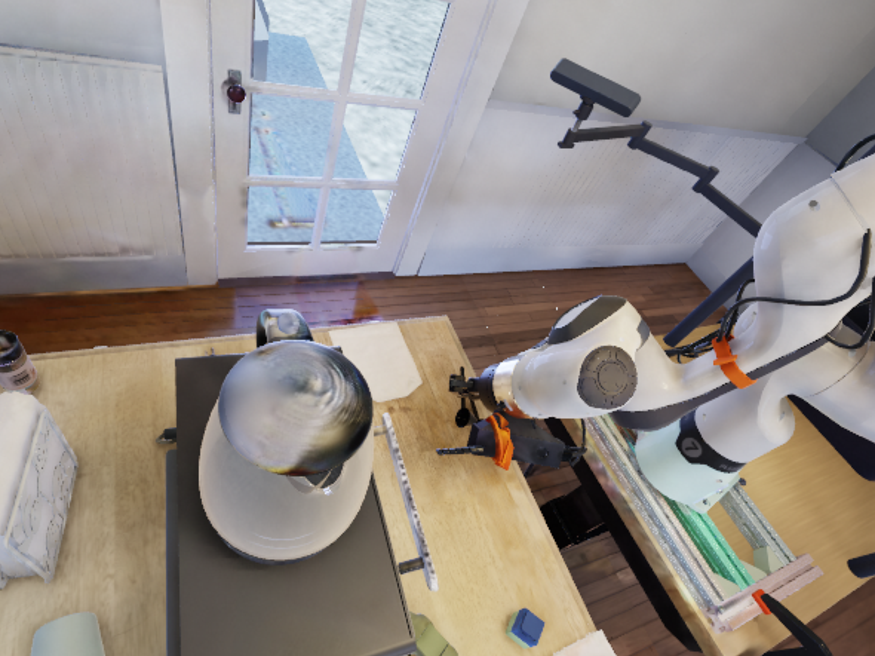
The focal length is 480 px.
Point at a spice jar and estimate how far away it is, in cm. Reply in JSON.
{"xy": [0, 358], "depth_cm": 62.0}
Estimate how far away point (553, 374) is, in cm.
53.5
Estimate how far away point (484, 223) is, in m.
2.309
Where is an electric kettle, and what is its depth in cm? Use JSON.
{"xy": [295, 388], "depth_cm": 34.6}
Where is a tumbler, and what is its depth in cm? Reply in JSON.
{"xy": [63, 647], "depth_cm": 48.9}
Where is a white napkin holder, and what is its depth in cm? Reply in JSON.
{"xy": [27, 440], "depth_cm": 51.3}
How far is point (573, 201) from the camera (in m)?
2.383
